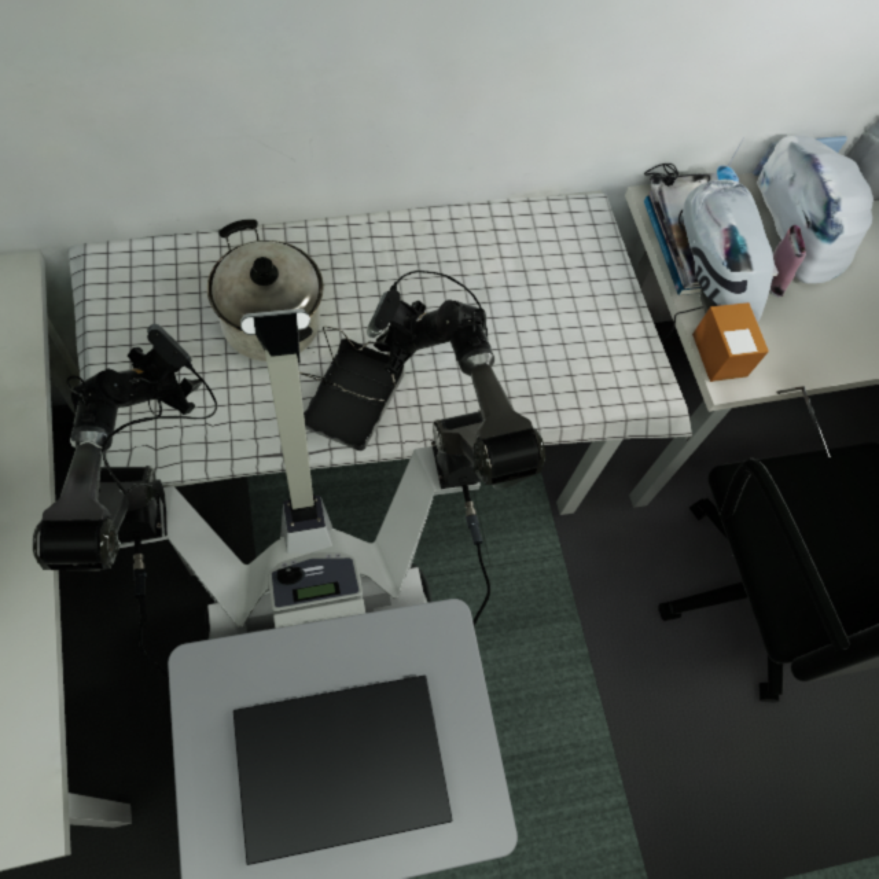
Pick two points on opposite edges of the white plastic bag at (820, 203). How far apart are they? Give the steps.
Actual span ≈ 32.6 cm
Opposite edges: (792, 136), (847, 266)
Span in pixels = √((847 - 792)² + (266 - 136)²) = 141 px
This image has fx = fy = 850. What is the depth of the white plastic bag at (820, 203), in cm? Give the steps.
Distance = focal length × actual span / span in pixels = 850 × 32.6 / 141 = 196.5 cm
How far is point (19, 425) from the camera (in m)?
1.641
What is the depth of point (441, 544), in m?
2.403
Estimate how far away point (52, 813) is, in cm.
136.2
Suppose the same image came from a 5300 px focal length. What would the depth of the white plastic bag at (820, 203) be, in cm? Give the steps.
Distance = focal length × actual span / span in pixels = 5300 × 32.6 / 141 = 1225.4 cm
